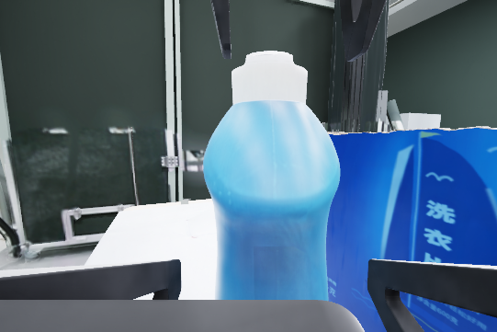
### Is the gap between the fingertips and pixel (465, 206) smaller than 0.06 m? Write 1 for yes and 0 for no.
0

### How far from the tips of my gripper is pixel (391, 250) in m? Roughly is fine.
0.09

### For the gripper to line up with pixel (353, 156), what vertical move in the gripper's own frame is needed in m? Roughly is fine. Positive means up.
+0.05

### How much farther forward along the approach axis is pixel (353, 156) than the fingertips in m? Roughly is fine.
0.07

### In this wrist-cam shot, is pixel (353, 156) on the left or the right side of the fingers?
right

